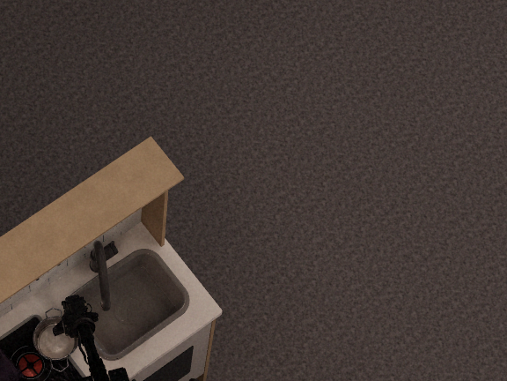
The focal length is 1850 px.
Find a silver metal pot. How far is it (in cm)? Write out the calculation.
Pixel: (42, 337)
Edge pixels: (42, 320), (68, 363)
Size in pixels = √((68 - 42)² + (363 - 320)²) = 50 px
Physical size ≈ 11.4 cm
Depth = focal length × physical size / size in pixels = 1850 × 11.4 / 50 = 421.8 cm
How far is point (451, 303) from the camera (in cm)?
477.8
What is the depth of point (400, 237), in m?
4.845
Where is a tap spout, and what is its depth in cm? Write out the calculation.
Pixel: (101, 265)
Edge pixels: (96, 240), (107, 310)
Size in pixels = √((107 - 96)² + (310 - 240)²) = 71 px
Physical size ≈ 15.6 cm
Depth = focal length × physical size / size in pixels = 1850 × 15.6 / 71 = 406.5 cm
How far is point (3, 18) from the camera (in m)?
5.059
